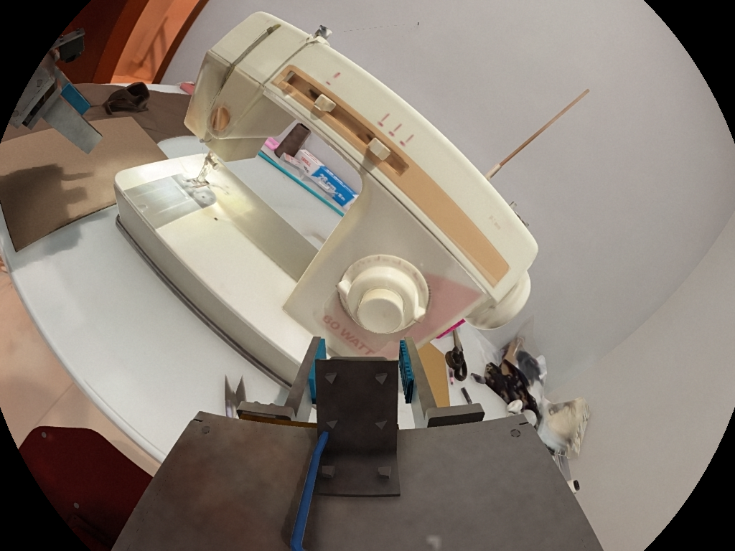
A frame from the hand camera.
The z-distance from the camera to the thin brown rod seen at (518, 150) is 21.6 cm.
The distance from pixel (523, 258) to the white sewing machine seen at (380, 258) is 12.2 cm.
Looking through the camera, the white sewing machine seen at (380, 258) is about 20.9 cm away.
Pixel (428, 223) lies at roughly 19.3 cm from the camera.
